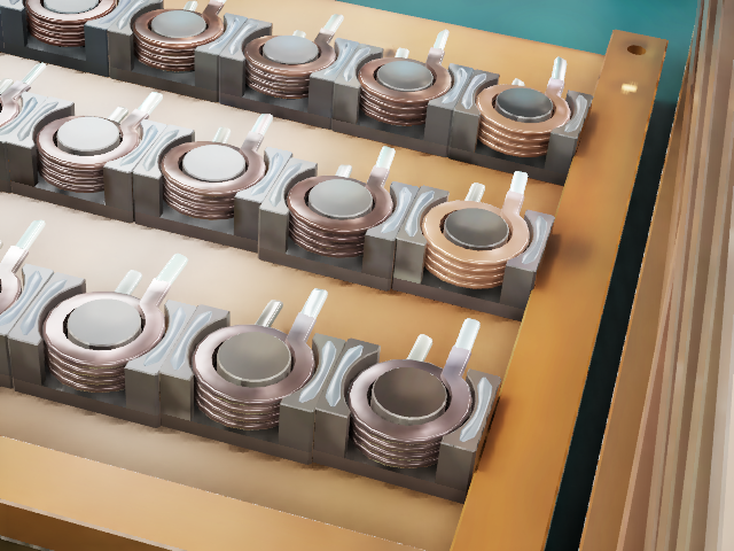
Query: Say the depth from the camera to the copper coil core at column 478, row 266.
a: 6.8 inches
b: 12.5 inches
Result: b
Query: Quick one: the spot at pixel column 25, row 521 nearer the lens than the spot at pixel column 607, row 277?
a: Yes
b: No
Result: a
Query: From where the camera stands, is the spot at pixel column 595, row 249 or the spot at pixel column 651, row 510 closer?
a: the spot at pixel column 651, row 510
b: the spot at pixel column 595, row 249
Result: a
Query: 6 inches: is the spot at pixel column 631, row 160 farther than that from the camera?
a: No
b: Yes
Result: b
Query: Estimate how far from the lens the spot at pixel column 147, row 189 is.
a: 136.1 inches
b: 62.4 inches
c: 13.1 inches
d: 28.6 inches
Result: c
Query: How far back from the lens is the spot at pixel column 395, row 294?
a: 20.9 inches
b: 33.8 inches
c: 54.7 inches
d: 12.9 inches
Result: d
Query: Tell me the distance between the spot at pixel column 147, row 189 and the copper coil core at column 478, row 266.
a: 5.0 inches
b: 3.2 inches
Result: b
